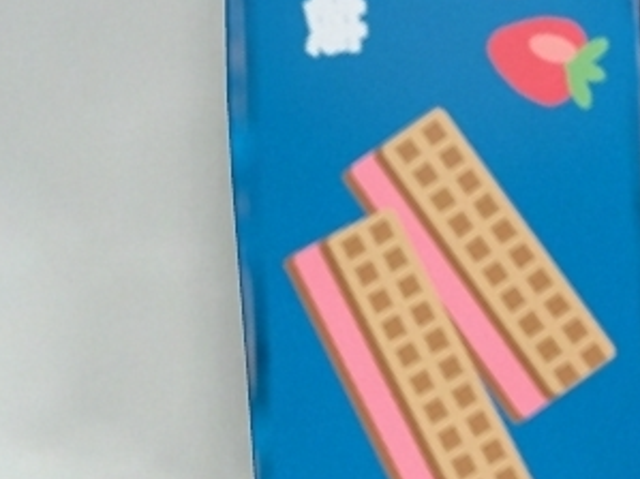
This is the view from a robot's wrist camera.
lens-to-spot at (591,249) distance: 3.0 in
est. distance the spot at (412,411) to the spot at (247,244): 1.2 in
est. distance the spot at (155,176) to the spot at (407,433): 3.0 in
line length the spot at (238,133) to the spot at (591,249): 1.9 in
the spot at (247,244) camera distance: 3.3 in
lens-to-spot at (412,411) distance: 3.1 in
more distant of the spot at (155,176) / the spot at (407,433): the spot at (155,176)
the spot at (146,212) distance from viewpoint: 5.1 in
